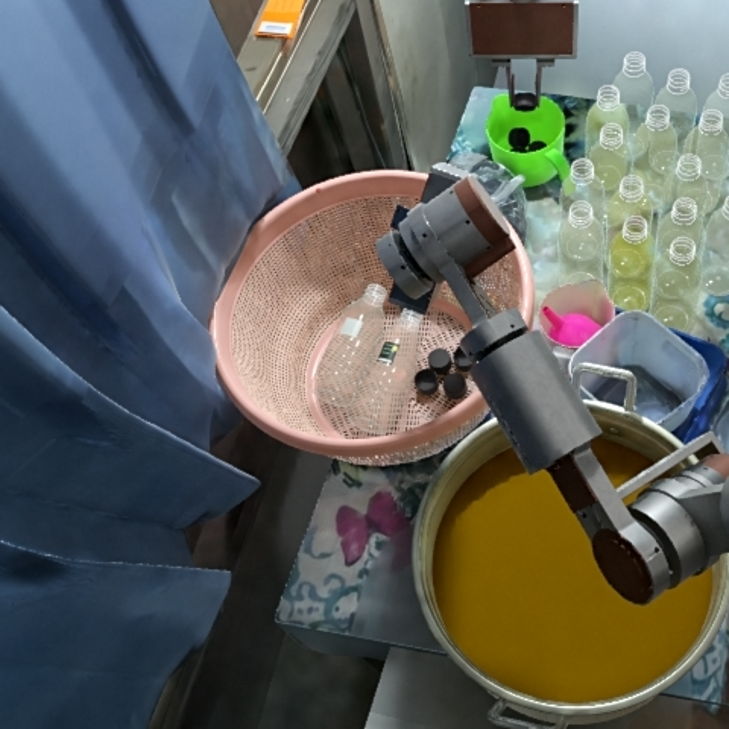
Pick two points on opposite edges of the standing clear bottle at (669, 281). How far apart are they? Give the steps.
Real span ≈ 6.1 cm
Edges: (653, 278), (699, 287)
Span in the image = sqrt((699 - 653)^2 + (287 - 278)^2) = 47 px
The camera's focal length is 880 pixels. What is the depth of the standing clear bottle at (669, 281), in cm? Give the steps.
Distance from the camera = focal length * real span / span in the image = 880 * 6.1 / 47 = 114.2 cm
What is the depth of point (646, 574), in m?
0.709
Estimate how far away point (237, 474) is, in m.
0.946
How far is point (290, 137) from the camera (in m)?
1.179
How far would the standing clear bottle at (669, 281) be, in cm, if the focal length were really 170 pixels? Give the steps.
Distance from the camera = focal length * real span / span in the image = 170 * 6.1 / 47 = 22.1 cm
